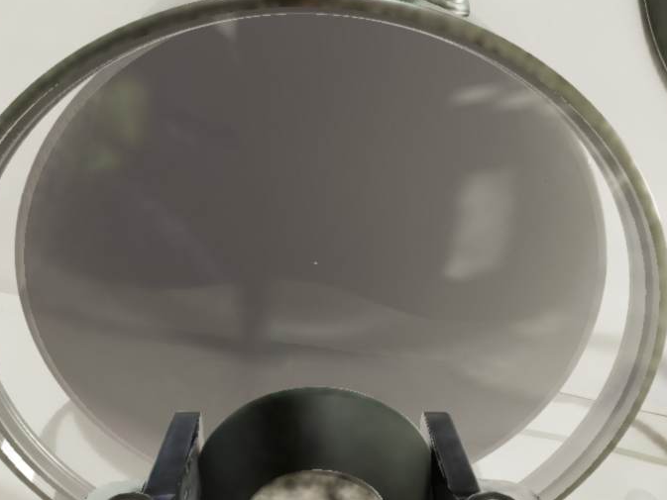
[INFO] range to the clear glass lid at <487, 248>: 16 centimeters.
[INFO] the spot at <488, 24> camera range: 31 centimeters.
[INFO] lens-to-spot at <413, 464> distance: 15 centimeters.
[INFO] the spot at <393, 425> distance to camera: 15 centimeters.
[INFO] depth of the spot at <208, 11>: 15 centimeters.
[INFO] depth of the spot at <268, 485>: 15 centimeters.
[INFO] depth to the spot at <174, 496>: 14 centimeters.
[INFO] sensor-to-spot at <614, 75> distance: 32 centimeters.
